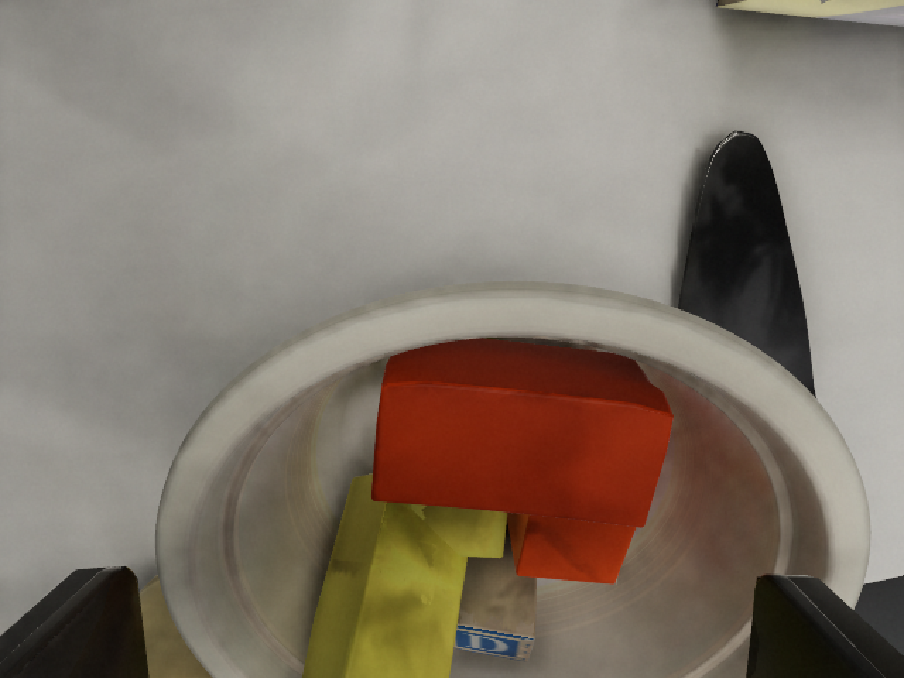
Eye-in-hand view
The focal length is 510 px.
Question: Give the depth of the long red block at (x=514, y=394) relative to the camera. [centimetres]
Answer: 10.1 centimeters.

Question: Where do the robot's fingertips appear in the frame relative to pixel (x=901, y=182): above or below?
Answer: Below.

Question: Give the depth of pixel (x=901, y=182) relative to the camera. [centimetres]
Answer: 13.3 centimeters.

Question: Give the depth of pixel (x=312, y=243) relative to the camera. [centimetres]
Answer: 14.3 centimeters.

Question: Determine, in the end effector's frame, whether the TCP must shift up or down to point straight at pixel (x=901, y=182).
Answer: Up.

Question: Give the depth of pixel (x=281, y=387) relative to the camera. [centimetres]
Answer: 9.1 centimeters.

